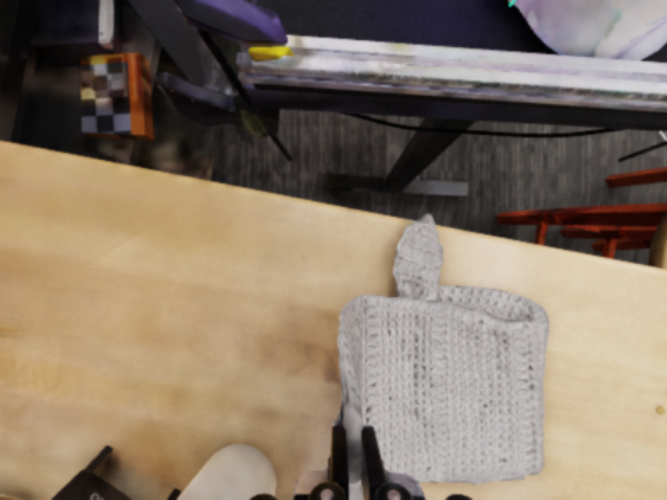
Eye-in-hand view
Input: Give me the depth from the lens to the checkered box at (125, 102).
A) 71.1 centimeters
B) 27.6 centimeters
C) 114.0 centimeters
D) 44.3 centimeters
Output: A)
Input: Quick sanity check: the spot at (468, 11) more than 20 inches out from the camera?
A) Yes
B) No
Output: B)
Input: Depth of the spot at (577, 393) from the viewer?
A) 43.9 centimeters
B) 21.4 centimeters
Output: B)
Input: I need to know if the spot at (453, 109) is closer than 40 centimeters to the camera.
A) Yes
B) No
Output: A)
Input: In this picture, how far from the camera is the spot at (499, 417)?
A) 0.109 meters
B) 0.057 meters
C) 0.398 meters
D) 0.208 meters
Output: D)
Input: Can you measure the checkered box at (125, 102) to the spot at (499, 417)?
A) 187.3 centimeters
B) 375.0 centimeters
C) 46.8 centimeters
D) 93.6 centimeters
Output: D)
